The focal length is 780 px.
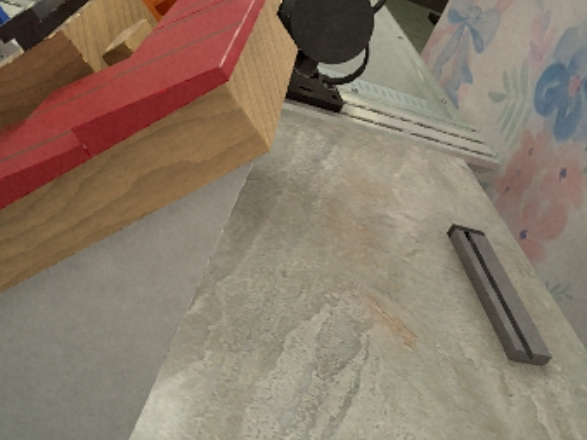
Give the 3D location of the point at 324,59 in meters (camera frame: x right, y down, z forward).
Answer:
(0.021, -0.108, 0.521)

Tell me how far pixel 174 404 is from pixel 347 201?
0.979 ft

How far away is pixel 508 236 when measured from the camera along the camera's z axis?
75.4cm

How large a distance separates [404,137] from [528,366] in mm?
341

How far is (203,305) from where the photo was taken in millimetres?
502

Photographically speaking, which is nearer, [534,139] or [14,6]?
[14,6]

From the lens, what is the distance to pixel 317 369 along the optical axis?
1.623 feet

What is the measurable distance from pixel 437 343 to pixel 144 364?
418mm

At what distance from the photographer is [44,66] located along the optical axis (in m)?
0.200

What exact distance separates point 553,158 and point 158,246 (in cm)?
73.3

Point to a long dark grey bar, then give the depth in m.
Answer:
(478, 260), 0.681 m

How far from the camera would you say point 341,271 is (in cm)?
59.3

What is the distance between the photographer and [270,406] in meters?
0.455

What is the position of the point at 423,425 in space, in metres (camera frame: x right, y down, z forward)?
(0.083, 0.130, 0.491)

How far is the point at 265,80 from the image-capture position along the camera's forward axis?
0.516 ft

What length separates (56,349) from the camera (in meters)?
0.176

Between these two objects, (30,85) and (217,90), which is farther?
(30,85)

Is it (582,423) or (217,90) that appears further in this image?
(582,423)
